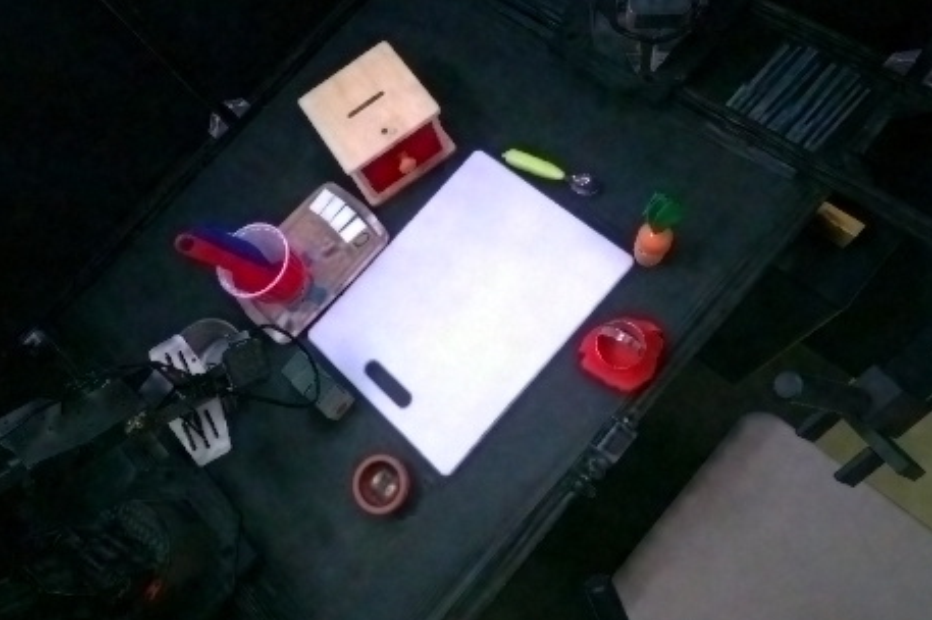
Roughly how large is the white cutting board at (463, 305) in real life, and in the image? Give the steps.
Real size ≈ 36.2 cm
Edge pixels: (375, 407), (554, 202)
Size in pixels = √((554 − 375)² + (407 − 202)²) = 272 px
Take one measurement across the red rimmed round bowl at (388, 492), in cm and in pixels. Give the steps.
Real size ≈ 6.7 cm
Edge pixels: (381, 454), (381, 513)
Size in pixels = 513 − 454 = 59 px
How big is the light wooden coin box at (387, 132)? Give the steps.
Real size ≈ 18.3 cm
Edge pixels: (342, 68), (418, 177)
Size in pixels = √((418 − 342)² + (177 − 68)²) = 133 px
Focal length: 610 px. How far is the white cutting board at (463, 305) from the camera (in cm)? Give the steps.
Distance = focal length × real size / size in pixels = 610 × 36.2 / 272 = 81.2 cm
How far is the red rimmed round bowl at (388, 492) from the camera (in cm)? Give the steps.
Distance = focal length × real size / size in pixels = 610 × 6.7 / 59 = 69.3 cm
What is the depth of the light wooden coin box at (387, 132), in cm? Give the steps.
Distance = focal length × real size / size in pixels = 610 × 18.3 / 133 = 83.9 cm
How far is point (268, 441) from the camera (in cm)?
81.7
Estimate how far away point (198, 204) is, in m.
0.97
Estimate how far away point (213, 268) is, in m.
0.93
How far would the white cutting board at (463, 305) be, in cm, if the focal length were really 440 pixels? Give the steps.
Distance = focal length × real size / size in pixels = 440 × 36.2 / 272 = 58.6 cm
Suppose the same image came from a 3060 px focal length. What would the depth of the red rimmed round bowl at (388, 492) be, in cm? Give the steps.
Distance = focal length × real size / size in pixels = 3060 × 6.7 / 59 = 347.5 cm
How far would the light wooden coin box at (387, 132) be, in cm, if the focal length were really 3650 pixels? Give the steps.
Distance = focal length × real size / size in pixels = 3650 × 18.3 / 133 = 502.2 cm
